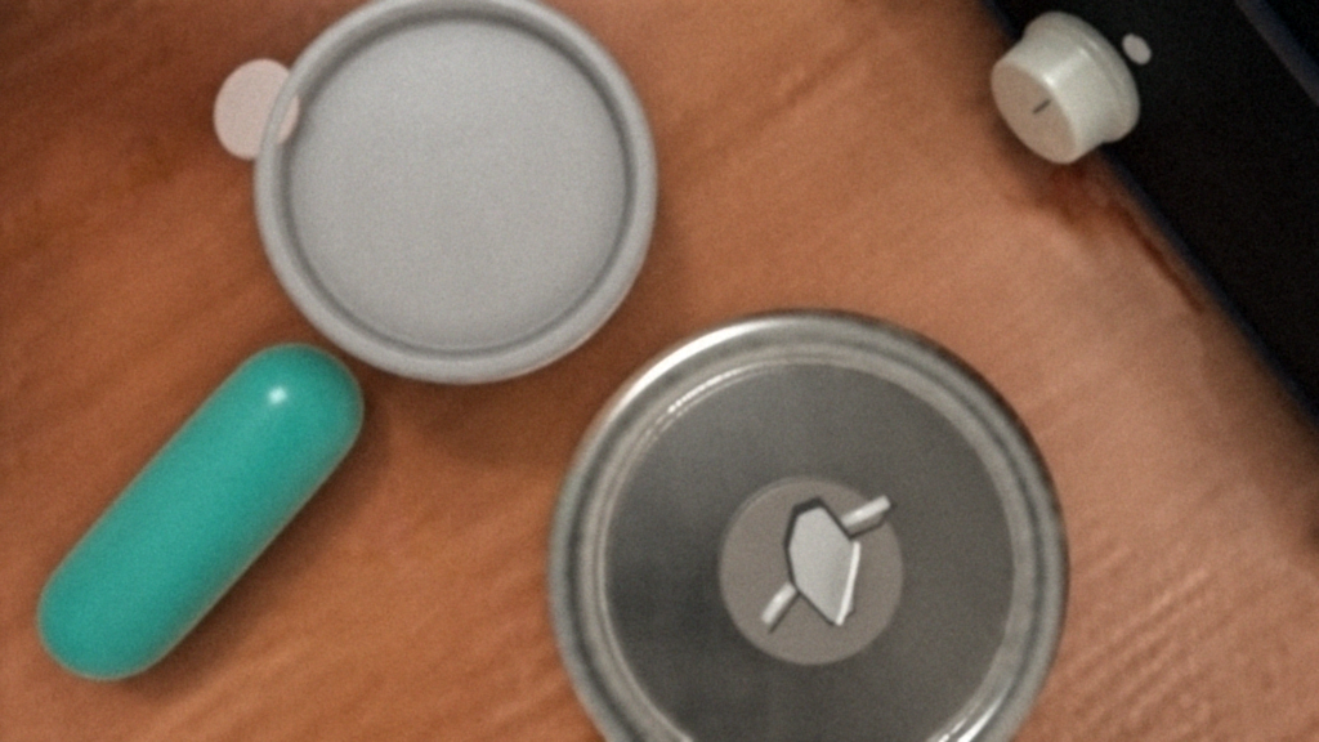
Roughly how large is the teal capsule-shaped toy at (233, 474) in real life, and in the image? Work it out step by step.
Physical span ~ 7.0 cm
Opposite edges: (62, 665), (338, 359)
Span in the image = sqrt((338 - 62)**2 + (665 - 359)**2) = 412 px
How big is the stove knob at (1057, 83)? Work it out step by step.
Physical span ~ 2.5 cm
Opposite edges: (1017, 43), (1114, 140)
Span in the image = sqrt((1114 - 1017)**2 + (140 - 43)**2) = 137 px
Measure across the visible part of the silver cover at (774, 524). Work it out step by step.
Physical span ~ 10.0 cm
Opposite edges: (550, 524), (1065, 524)
Span in the image = 1065 - 550 = 515 px
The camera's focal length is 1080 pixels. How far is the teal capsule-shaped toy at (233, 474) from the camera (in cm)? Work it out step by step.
Distance = focal length * physical span / span in the image = 1080 * 7.0 / 412 = 18.3 cm
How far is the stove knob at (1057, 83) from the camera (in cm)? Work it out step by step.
Distance = focal length * physical span / span in the image = 1080 * 2.5 / 137 = 19.7 cm
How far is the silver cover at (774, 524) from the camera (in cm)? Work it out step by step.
Distance = focal length * physical span / span in the image = 1080 * 10.0 / 515 = 21.0 cm
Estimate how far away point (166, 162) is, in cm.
21.4
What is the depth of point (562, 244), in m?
0.18
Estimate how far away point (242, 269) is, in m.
0.21
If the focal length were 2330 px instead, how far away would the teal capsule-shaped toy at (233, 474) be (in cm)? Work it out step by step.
Distance = focal length * physical span / span in the image = 2330 * 7.0 / 412 = 39.6 cm
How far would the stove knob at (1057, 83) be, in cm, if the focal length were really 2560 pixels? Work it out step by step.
Distance = focal length * physical span / span in the image = 2560 * 2.5 / 137 = 46.7 cm
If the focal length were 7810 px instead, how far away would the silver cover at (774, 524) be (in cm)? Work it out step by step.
Distance = focal length * physical span / span in the image = 7810 * 10.0 / 515 = 151.7 cm
